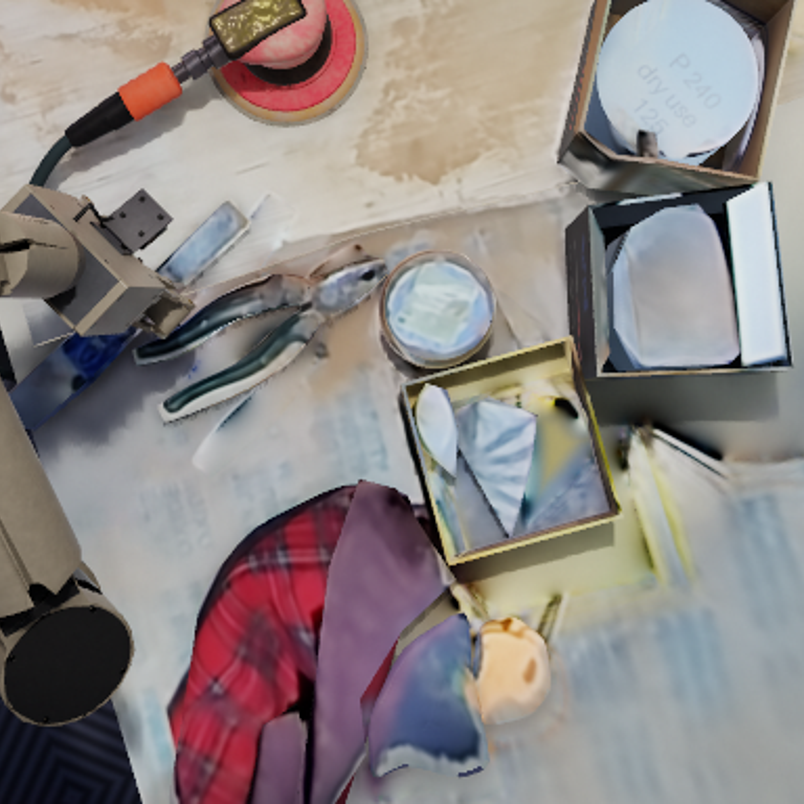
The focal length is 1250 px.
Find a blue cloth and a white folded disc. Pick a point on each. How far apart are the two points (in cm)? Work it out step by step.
Blue cloth: pixel (438, 712), depth ≈ 92.2 cm
White folded disc: pixel (434, 415), depth ≈ 89.9 cm
Gap in the image plane ≈ 21.9 cm
Depth gap = 92.2 - 89.9 = 2.3 cm
Straight-line distance = √(gap in the image plane² + depth gap²) = √(21.9² + 2.3²) = 22.0 cm
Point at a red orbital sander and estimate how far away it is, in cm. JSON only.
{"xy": [308, 63], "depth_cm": 91.5}
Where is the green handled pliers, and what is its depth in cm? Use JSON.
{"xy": [321, 308], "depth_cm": 94.6}
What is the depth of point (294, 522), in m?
0.932
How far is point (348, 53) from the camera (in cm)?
94.1
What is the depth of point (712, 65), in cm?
88.3
